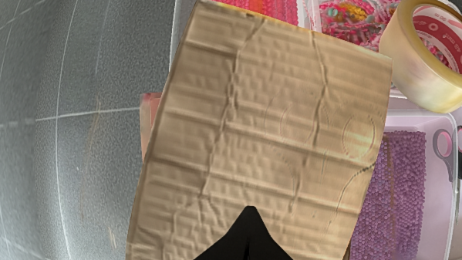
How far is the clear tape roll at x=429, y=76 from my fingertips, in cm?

~15.6 cm.

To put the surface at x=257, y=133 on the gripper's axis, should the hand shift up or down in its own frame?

Up.

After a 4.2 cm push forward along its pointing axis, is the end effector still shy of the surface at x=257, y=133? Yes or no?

No.

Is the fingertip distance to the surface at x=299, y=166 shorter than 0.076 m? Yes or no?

Yes.

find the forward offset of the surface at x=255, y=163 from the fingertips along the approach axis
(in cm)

~2.0 cm.

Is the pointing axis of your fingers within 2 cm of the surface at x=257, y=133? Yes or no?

No.

